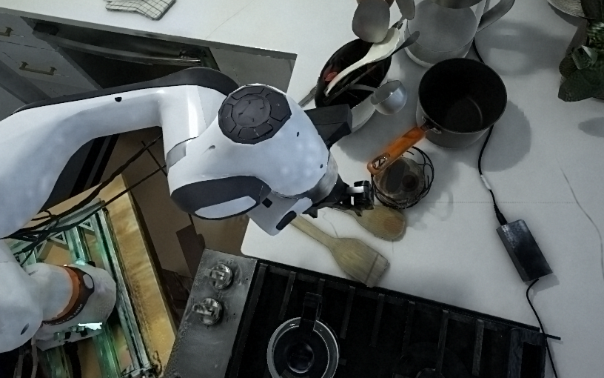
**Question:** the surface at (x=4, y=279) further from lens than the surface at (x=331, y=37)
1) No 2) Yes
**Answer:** 1

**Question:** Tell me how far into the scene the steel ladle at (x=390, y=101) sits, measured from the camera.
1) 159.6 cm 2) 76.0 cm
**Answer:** 2

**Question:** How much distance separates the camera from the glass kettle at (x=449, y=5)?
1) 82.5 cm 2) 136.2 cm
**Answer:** 1

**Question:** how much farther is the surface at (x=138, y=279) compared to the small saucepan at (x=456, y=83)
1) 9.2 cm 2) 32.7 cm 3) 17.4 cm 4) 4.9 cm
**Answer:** 3

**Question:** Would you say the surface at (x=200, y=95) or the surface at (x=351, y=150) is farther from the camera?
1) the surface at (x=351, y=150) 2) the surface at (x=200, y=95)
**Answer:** 1

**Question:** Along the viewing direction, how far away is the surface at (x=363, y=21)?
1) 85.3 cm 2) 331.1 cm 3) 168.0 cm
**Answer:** 1

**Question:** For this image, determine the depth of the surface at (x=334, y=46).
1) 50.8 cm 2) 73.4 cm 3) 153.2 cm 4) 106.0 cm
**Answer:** 4

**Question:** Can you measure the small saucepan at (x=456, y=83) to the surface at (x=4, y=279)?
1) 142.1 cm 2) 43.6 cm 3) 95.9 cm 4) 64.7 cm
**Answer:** 3

